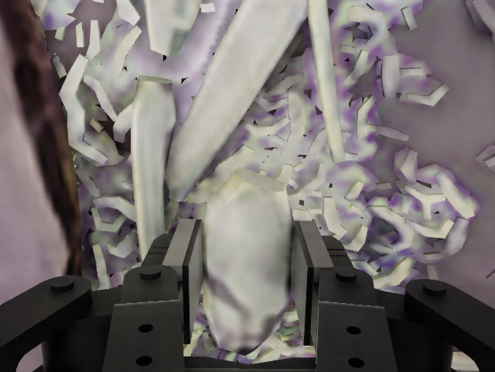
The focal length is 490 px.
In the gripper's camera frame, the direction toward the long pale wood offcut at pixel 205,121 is up.
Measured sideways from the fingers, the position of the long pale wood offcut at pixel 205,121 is 14 mm to the left.
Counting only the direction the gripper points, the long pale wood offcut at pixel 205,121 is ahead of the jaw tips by 18 mm.
